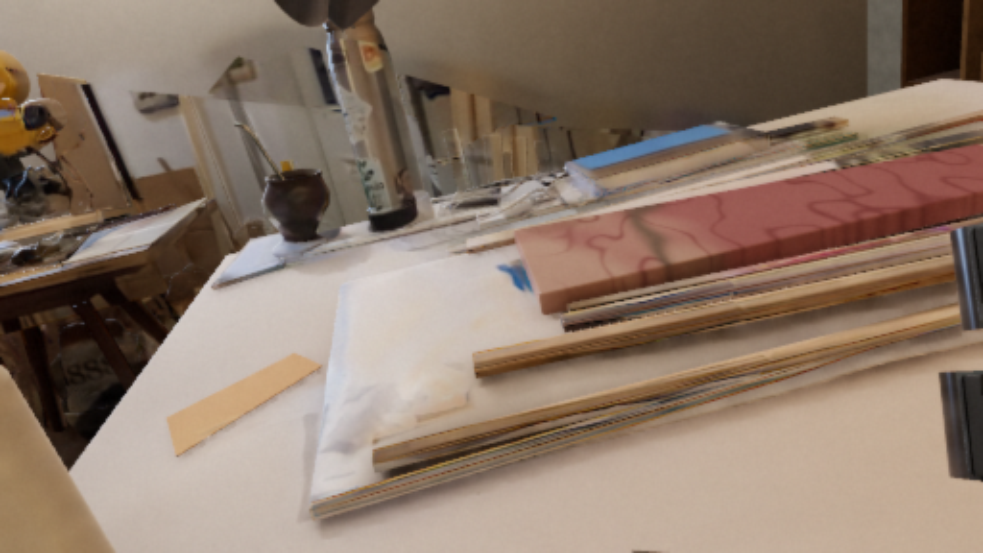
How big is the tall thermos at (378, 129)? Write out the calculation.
Actual size ≈ 25.1 cm
Edges: (355, 38), (404, 228)
Apparent size = √((404 - 355)² + (228 - 38)²) = 196 px
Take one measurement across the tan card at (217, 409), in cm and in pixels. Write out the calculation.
Actual size ≈ 12.8 cm
Edges: (170, 438), (302, 357)
Apparent size = √((302 - 170)² + (438 - 357)²) = 155 px
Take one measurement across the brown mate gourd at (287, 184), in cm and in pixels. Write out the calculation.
Actual size ≈ 7.8 cm
Edges: (265, 191), (322, 174)
Apparent size = √((322 - 265)² + (191 - 174)²) = 59 px
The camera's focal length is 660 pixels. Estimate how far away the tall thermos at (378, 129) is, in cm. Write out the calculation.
Distance = focal length · actual size / apparent size = 660 · 25.1 / 196 = 84.5 cm
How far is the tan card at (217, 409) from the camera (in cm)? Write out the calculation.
Distance = focal length · actual size / apparent size = 660 · 12.8 / 155 = 54.5 cm
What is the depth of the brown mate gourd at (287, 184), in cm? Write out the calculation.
Distance = focal length · actual size / apparent size = 660 · 7.8 / 59 = 87.3 cm
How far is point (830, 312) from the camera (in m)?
0.470
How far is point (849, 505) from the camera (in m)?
0.326
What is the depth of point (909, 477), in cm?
33.5
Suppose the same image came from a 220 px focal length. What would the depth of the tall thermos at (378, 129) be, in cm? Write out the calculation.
Distance = focal length · actual size / apparent size = 220 · 25.1 / 196 = 28.2 cm
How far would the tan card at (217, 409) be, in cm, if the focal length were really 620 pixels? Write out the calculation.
Distance = focal length · actual size / apparent size = 620 · 12.8 / 155 = 51.2 cm
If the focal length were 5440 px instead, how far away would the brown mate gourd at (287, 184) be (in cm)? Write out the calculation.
Distance = focal length · actual size / apparent size = 5440 · 7.8 / 59 = 719.2 cm
